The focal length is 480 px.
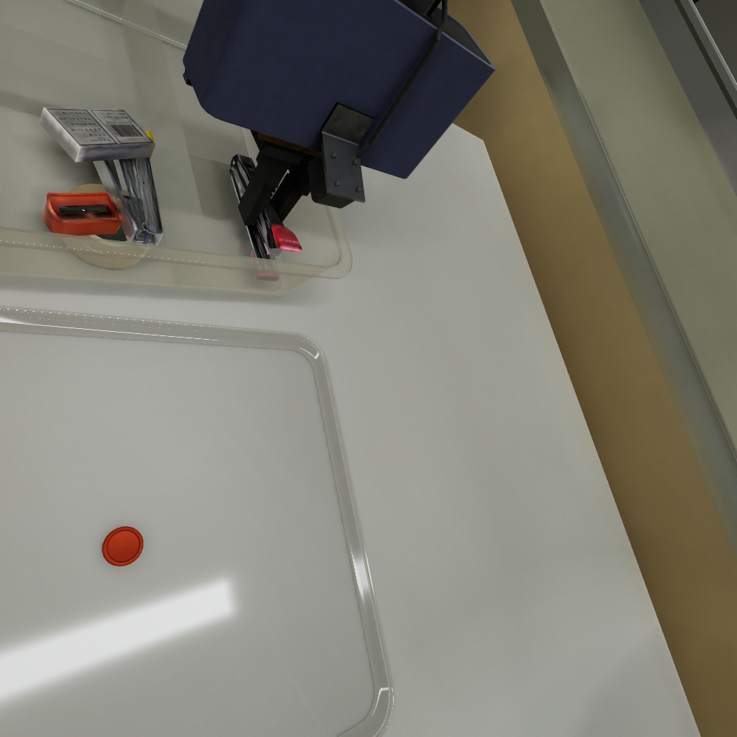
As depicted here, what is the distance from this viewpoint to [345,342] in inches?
15.13

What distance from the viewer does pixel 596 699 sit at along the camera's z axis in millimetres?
426

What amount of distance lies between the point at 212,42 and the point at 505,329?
424 millimetres

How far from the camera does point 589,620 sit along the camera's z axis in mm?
462

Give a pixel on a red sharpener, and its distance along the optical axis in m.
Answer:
(75, 212), 0.253 m

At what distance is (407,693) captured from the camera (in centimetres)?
30.8

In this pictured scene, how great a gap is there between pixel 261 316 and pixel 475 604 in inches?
10.74

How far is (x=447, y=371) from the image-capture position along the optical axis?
1.501 feet

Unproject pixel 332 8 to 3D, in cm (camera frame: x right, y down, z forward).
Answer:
(-1.6, -15.6, 21.0)

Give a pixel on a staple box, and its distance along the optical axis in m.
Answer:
(95, 142), 0.263 m

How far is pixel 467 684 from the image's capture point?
1.119 feet

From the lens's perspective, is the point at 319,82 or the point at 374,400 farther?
the point at 374,400

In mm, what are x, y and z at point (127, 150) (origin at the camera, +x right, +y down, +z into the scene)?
(-141, -128, 282)

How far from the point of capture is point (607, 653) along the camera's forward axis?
0.46 meters

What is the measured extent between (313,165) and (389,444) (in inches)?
8.19

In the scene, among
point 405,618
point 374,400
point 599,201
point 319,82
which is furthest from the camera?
point 599,201

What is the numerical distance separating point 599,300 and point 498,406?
23.9 cm

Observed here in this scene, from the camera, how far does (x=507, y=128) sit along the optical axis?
716 millimetres

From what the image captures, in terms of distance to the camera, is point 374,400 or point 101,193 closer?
point 101,193
